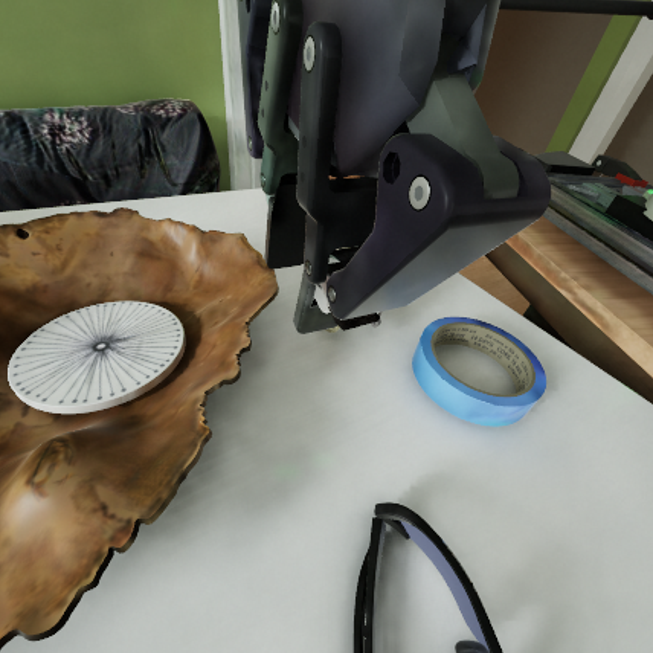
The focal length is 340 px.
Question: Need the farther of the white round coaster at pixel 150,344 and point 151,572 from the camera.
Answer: The white round coaster at pixel 150,344

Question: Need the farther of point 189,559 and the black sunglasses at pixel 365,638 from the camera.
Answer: Point 189,559

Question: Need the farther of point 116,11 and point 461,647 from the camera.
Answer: Point 116,11

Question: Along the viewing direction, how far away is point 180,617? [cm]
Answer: ~14.9 cm

